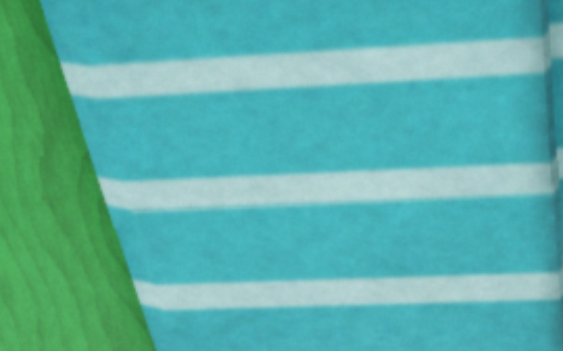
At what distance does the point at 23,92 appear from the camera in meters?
0.23

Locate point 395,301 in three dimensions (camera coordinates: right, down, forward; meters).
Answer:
(0.023, 0.025, 0.240)

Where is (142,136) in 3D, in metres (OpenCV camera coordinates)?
(-0.026, -0.007, 0.225)

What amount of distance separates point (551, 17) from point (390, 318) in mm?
74

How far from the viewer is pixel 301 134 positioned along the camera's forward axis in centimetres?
21.9

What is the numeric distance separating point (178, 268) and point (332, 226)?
3.5 cm

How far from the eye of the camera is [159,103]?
22.0cm

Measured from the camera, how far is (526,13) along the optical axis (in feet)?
0.65

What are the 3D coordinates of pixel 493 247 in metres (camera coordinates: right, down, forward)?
(0.040, 0.014, 0.228)

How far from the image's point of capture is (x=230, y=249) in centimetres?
23.9

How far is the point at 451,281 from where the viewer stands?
0.770 feet

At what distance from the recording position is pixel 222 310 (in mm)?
250

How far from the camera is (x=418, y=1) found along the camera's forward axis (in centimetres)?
19.9

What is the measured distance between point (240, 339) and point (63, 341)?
0.05 m

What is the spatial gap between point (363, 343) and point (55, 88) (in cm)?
8.1

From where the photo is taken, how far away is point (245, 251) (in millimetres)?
239

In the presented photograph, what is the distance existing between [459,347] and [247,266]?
47mm

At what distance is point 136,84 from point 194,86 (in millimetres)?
11
